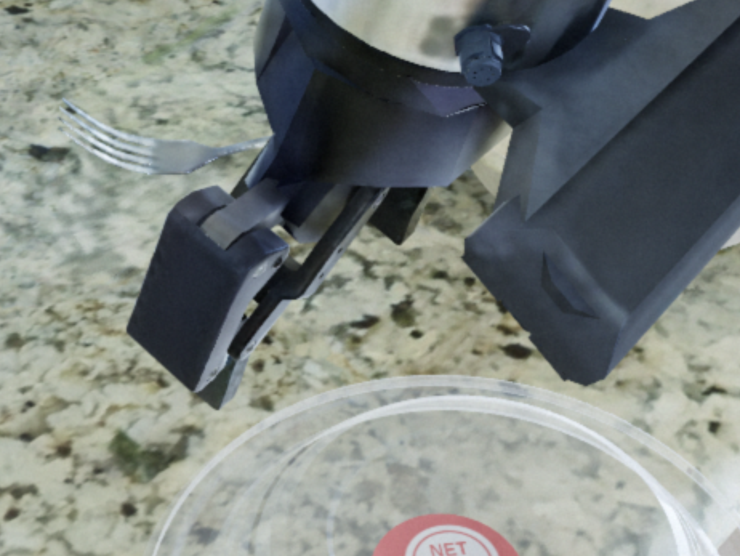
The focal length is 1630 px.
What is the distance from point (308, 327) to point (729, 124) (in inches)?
11.43

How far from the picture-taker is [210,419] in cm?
61.0

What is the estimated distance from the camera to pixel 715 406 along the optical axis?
633 millimetres

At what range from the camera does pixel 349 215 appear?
45.1 cm

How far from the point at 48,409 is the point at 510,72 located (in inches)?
11.42

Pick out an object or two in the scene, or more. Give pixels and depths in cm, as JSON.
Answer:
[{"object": "silver fork", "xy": [185, 162], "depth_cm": 72.5}]

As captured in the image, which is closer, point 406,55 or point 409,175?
point 406,55

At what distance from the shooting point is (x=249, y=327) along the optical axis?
46.3 centimetres

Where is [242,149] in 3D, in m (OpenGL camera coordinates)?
(-0.057, 0.057, -0.726)

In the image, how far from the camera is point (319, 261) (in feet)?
1.49

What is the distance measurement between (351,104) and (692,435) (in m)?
0.27

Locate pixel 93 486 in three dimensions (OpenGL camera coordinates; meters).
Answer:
(-0.098, -0.074, -0.582)

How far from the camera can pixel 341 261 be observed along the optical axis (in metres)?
0.68

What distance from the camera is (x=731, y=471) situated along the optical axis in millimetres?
609

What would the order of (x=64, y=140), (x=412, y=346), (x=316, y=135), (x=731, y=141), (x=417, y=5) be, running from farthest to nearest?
(x=64, y=140) > (x=412, y=346) > (x=316, y=135) > (x=731, y=141) > (x=417, y=5)

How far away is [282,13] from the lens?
0.41 metres

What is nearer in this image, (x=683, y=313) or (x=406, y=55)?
(x=406, y=55)

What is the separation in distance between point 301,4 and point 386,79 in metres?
0.03
